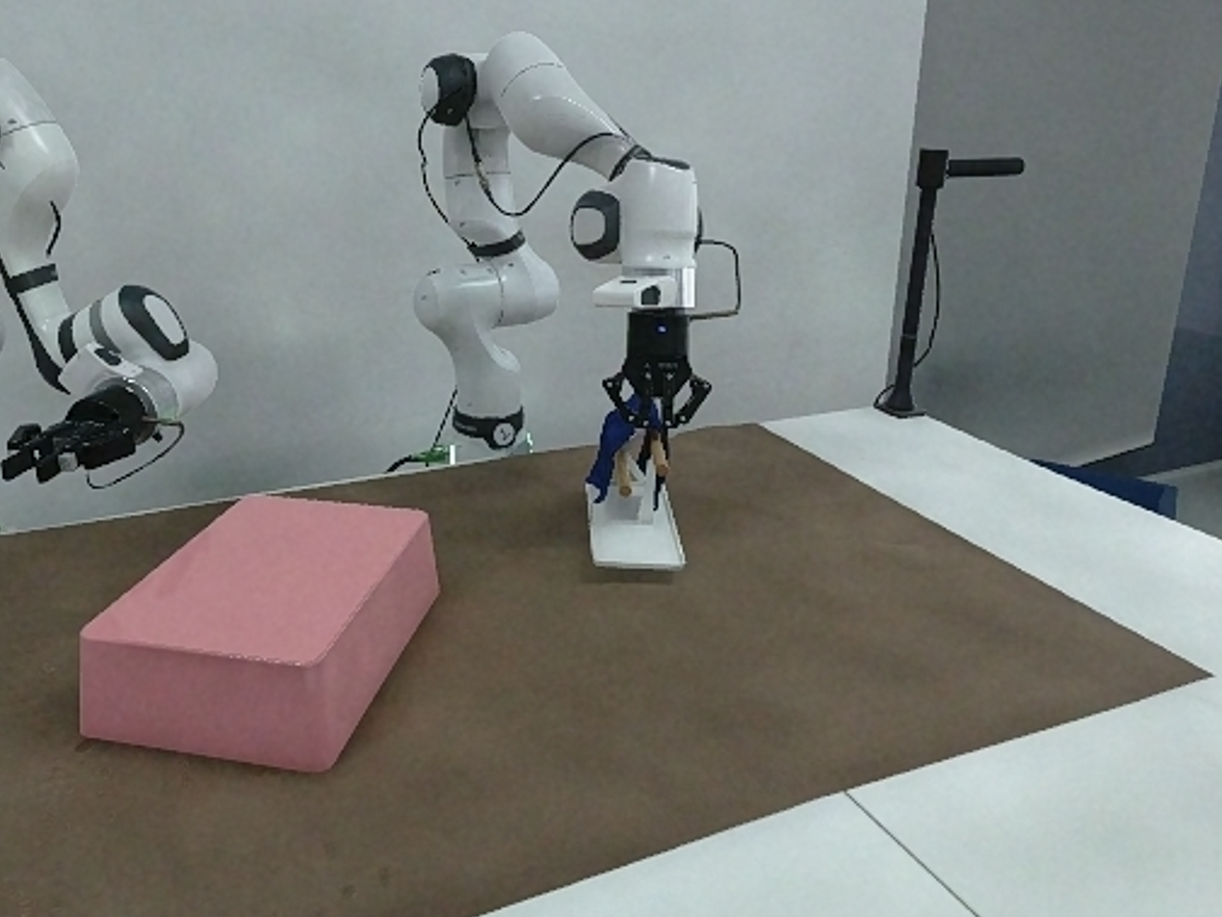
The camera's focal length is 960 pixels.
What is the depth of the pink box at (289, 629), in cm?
90.4
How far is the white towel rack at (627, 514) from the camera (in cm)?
116.8
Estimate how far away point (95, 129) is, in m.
1.664
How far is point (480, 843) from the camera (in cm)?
74.2
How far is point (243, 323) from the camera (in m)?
1.846
